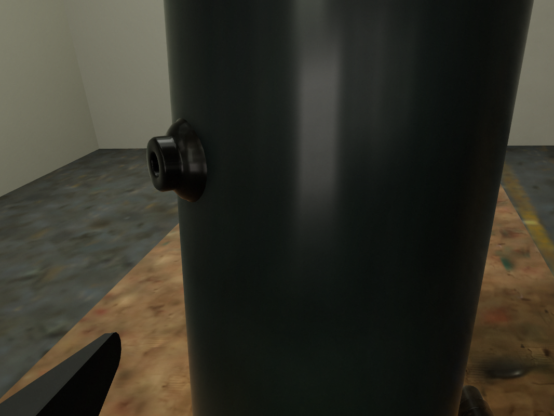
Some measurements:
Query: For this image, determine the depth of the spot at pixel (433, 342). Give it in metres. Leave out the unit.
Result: 0.103
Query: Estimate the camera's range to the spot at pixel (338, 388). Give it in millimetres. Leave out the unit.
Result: 102
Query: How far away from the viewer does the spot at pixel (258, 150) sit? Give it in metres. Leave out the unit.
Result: 0.088
